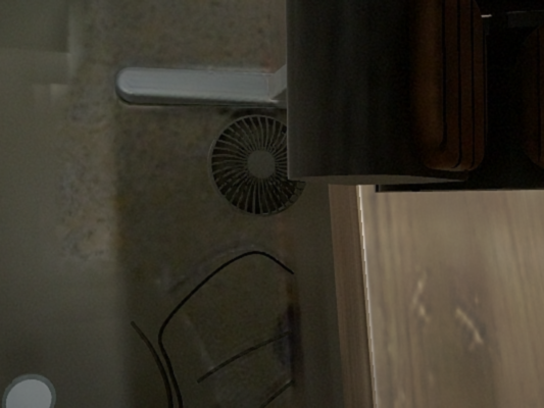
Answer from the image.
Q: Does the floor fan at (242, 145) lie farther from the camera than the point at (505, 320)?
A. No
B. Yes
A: B
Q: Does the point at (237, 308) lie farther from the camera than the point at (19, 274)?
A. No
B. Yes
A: B
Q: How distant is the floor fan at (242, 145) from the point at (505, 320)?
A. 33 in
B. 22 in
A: A
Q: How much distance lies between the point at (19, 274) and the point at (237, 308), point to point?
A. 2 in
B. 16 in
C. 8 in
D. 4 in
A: B
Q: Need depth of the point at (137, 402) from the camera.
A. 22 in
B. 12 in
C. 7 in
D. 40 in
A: D
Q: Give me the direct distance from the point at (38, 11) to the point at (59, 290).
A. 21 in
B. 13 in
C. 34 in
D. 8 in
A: A
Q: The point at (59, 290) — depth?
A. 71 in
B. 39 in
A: B
